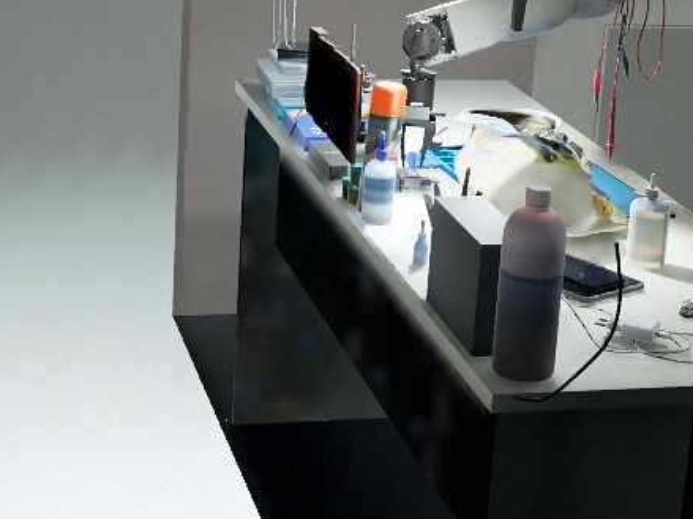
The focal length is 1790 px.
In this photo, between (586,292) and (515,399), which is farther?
(586,292)

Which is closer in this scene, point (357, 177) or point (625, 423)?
point (625, 423)

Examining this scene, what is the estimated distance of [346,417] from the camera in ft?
13.061

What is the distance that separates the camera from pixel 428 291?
2455 millimetres

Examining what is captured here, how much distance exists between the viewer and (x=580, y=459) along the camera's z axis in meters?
2.259

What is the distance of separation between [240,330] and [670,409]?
1.709 meters

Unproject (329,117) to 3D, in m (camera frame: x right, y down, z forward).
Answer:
(-0.029, -0.236, 2.977)

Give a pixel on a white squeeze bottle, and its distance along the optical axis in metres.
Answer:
(652, 253), 2.652 metres

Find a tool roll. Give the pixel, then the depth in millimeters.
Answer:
[333,82], 2941 millimeters

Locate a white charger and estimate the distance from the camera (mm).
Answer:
(649,335), 2341 mm

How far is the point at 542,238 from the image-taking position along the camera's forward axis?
2139 mm

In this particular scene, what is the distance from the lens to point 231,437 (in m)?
3.855

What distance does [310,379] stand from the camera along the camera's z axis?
3930mm

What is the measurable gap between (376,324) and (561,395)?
869mm

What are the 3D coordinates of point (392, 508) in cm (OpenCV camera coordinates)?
(9.1, 49.5, 357.3)

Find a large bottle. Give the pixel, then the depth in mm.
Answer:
(539, 243), 2139 mm

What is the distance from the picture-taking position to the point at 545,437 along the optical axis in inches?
88.07

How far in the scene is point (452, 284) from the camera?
2348mm

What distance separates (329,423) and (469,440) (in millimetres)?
1428

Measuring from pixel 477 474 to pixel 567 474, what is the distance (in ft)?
0.898

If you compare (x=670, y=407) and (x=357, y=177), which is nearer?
(x=670, y=407)
